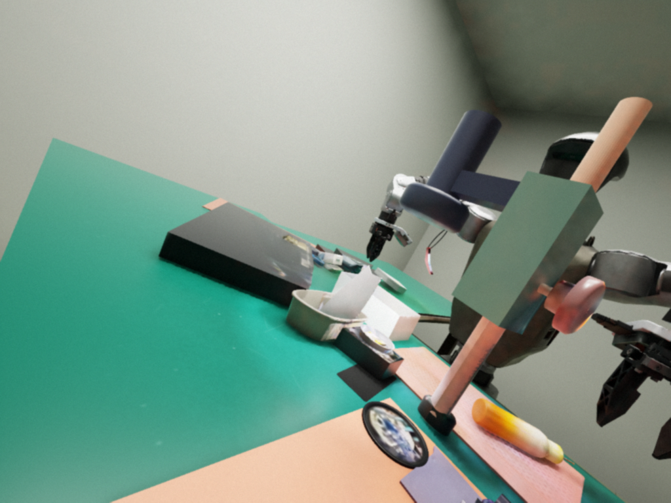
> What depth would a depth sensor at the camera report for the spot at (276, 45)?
154.8 cm
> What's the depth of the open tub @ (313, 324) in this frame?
37.7 cm
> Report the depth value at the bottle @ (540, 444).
36.1 cm
